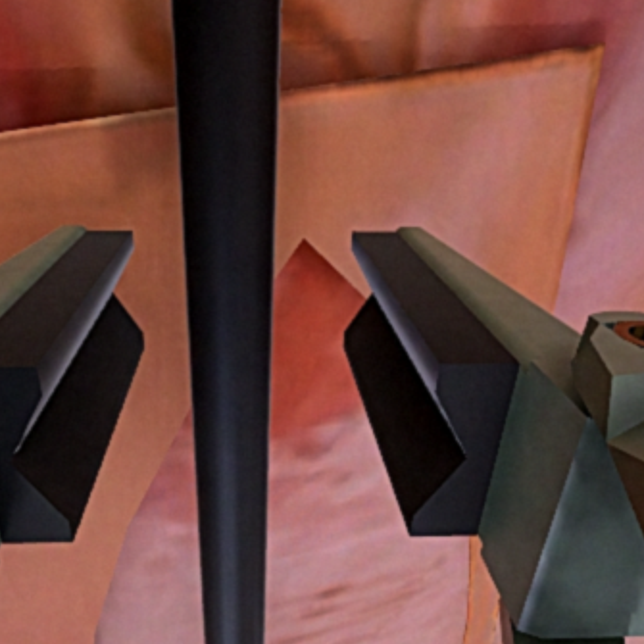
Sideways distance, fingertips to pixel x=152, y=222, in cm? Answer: 1.8 centimeters left.
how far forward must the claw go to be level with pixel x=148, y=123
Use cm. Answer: 2.1 centimeters.
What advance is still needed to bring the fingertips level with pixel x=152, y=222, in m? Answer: 0.021 meters.
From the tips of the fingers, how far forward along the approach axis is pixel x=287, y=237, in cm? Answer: 2.8 centimeters.
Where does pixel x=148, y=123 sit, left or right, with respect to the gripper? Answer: Left.
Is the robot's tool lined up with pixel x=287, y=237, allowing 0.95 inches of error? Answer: Yes.
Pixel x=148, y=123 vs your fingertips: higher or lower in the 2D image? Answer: Higher.
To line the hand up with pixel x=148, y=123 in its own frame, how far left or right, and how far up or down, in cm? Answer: 1.7 centimeters left / 2.5 centimeters up.
